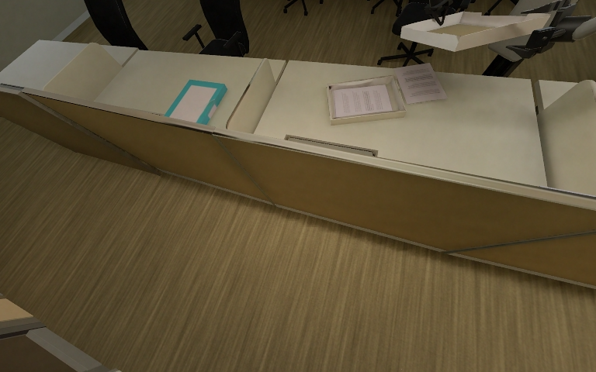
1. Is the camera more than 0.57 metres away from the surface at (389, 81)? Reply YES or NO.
YES.
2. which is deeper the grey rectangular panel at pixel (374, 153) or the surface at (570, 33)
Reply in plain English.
Comparing the surface at (570, 33) and the grey rectangular panel at pixel (374, 153), the more distant object is the grey rectangular panel at pixel (374, 153).
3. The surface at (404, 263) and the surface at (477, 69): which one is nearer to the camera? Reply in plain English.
Between the surface at (477, 69) and the surface at (404, 263), the nearer to the camera turns out to be the surface at (404, 263).
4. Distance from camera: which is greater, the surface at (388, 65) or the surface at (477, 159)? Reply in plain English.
Between the surface at (388, 65) and the surface at (477, 159), the object deeper in the scene is the surface at (388, 65).
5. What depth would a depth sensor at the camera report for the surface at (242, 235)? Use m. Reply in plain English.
Relative to the camera, the surface at (242, 235) sits at a depth of 1.79 metres.
